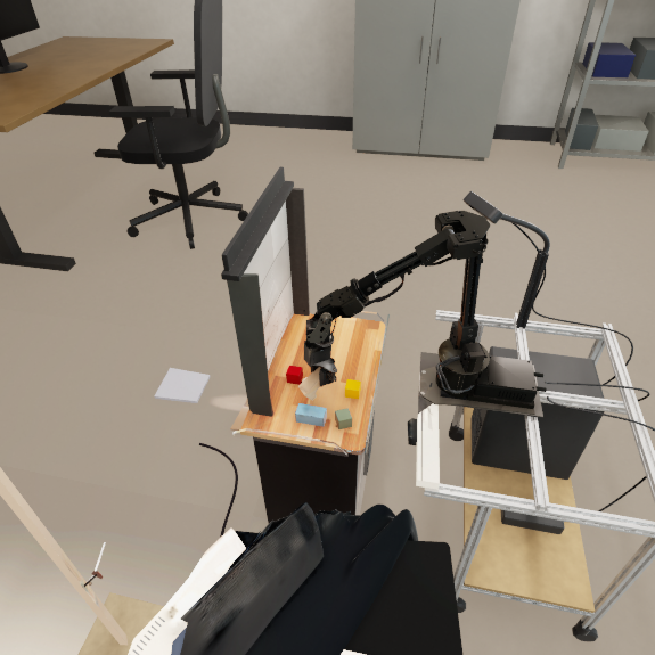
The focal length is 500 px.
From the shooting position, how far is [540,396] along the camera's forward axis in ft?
3.660

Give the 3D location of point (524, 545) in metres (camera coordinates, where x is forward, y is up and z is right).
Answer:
(1.222, -0.521, 0.472)

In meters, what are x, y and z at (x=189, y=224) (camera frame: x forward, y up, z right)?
(2.535, 0.524, -0.704)

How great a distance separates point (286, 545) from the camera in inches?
33.66

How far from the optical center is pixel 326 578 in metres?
0.827

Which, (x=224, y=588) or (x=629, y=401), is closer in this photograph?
(x=224, y=588)

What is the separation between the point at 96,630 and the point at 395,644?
841mm

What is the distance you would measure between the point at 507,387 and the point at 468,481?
1.444ft

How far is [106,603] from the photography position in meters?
1.274

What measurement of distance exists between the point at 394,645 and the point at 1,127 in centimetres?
214.5

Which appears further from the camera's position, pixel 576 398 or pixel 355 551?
pixel 576 398

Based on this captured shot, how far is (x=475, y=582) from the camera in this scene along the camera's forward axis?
1.158m

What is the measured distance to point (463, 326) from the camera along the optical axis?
96.9 centimetres

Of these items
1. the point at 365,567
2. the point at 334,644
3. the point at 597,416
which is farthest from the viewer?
the point at 597,416

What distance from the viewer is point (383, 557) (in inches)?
33.88

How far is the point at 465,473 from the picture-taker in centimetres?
136.9

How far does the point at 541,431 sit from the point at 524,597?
1.224ft

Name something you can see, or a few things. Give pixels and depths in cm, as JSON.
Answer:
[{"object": "black jacket", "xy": [340, 567], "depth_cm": 84.0}, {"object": "blue block", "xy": [312, 411], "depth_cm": 102.8}]
